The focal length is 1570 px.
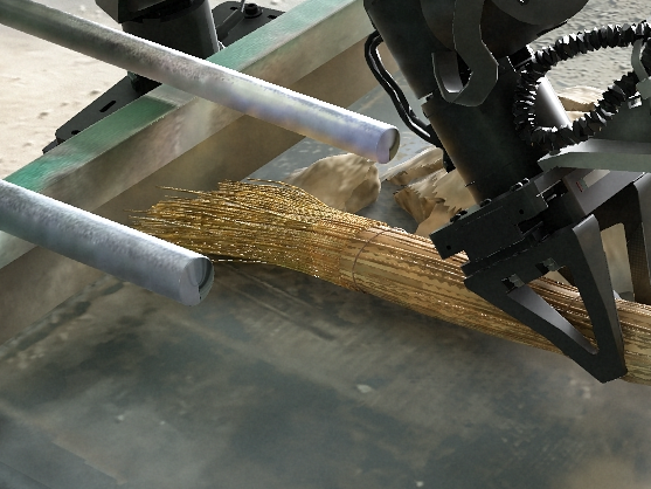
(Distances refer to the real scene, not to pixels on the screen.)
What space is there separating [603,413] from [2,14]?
0.447 meters

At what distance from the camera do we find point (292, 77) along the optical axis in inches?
36.81

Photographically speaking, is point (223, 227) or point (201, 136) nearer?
point (223, 227)

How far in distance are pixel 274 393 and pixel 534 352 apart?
0.428ft

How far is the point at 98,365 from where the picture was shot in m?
0.777

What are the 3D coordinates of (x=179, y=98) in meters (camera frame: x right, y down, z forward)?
(-0.081, -0.080, 0.864)

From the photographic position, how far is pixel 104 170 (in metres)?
0.819

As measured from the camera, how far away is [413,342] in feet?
2.572

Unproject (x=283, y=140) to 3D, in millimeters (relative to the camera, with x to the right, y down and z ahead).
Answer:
(-26, -63, 951)

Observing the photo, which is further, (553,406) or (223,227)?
(223,227)

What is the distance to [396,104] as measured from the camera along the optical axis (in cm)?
78.0

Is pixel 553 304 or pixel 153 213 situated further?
pixel 153 213

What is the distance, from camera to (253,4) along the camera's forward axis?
3.803ft

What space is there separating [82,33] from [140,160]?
0.109 meters

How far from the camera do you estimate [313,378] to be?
762mm

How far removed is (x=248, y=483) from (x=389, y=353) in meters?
0.114

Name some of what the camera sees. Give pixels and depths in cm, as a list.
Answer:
- silver metal rod (201,77): 85.1 cm

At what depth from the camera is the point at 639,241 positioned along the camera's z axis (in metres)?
0.730
